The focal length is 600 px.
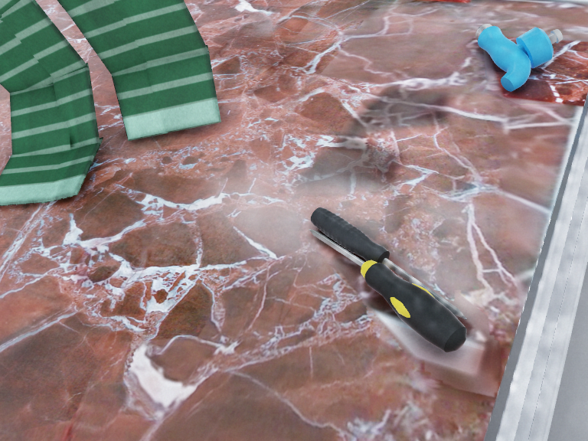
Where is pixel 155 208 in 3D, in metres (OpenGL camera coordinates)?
(-0.135, 0.012, -0.582)

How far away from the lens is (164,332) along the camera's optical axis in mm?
481

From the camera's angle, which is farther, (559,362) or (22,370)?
(22,370)

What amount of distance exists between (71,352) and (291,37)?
464 millimetres

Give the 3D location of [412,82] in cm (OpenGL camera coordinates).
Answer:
(12.7, 14.9, -64.4)

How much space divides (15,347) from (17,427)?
0.075 m

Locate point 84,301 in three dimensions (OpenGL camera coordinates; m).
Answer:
(-0.181, -0.070, -0.518)

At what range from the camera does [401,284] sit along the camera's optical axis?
0.441 meters

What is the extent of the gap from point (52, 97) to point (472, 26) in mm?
486

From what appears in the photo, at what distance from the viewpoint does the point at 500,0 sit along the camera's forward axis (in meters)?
0.722

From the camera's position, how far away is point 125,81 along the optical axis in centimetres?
65.6

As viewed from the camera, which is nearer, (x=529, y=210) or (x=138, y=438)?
(x=138, y=438)

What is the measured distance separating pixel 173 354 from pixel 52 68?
14.40 inches

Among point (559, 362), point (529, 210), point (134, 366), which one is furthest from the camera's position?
point (529, 210)

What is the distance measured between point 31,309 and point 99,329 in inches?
2.95

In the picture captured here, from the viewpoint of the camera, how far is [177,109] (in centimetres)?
64.8

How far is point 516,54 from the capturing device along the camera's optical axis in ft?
1.970

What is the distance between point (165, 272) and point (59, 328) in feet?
0.323

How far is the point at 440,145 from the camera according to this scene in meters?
0.570

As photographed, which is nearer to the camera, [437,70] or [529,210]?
[529,210]

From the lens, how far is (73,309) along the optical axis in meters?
0.514

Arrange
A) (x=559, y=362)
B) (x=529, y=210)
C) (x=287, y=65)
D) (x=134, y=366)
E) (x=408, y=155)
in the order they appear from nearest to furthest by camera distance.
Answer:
(x=559, y=362) < (x=134, y=366) < (x=529, y=210) < (x=408, y=155) < (x=287, y=65)

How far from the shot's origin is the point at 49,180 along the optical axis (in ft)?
2.071
